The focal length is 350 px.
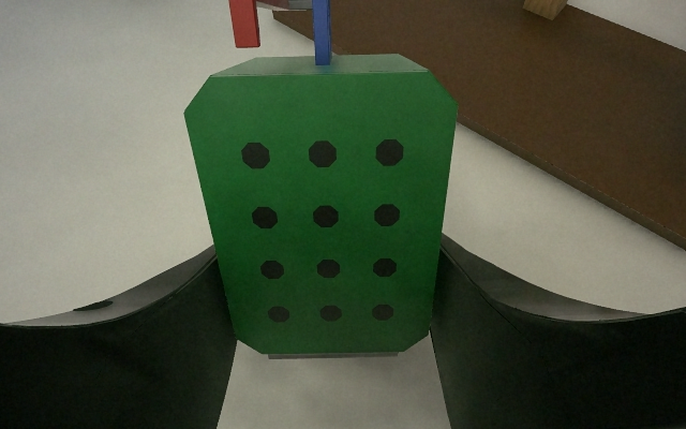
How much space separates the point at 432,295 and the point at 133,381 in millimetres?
82

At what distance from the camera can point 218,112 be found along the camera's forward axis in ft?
0.278

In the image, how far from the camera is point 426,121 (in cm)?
8.6

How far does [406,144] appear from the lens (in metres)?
0.088

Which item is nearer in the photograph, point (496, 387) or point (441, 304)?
point (496, 387)

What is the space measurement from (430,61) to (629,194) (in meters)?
0.146

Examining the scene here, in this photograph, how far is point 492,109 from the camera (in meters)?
0.225

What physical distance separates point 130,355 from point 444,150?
0.083 m

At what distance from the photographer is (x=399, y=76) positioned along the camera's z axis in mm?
81

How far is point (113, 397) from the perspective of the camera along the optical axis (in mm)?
65

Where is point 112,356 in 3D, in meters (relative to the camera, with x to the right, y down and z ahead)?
(-0.042, 0.026, 0.064)

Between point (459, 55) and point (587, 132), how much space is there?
97 millimetres

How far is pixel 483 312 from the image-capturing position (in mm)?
82

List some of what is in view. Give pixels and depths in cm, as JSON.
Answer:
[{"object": "green box", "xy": [284, 156], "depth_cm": 9.0}]

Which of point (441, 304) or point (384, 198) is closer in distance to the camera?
point (384, 198)

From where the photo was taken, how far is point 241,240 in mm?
102

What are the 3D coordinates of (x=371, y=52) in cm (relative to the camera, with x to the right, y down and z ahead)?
(2.0, -11.6, 25.3)

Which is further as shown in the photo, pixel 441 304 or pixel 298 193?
pixel 441 304
